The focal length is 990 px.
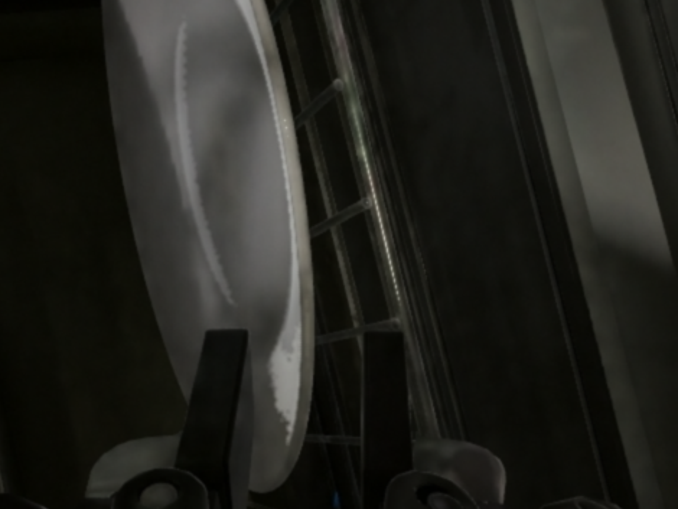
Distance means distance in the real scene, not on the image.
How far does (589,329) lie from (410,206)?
92 mm

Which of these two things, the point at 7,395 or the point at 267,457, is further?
the point at 7,395

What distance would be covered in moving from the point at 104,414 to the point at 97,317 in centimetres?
3.8

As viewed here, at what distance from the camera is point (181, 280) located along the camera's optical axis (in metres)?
0.31

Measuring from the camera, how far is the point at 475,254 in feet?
0.82

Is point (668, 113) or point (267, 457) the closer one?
point (668, 113)

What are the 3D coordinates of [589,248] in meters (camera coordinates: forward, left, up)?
(0.198, -0.050, 0.001)

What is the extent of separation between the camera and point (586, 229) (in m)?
0.20

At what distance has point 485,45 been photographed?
0.22 meters

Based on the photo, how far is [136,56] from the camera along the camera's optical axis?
308 millimetres

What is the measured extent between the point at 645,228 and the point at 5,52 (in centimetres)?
28.1

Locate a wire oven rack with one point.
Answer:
(391, 267)

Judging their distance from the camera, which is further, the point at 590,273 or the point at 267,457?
the point at 267,457

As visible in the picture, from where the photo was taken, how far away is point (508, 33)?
204mm

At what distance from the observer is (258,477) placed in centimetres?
24.6

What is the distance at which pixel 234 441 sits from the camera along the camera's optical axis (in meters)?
0.14

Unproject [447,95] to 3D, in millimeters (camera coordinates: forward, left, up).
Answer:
(245, -27, 39)

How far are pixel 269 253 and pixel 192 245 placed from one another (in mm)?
74
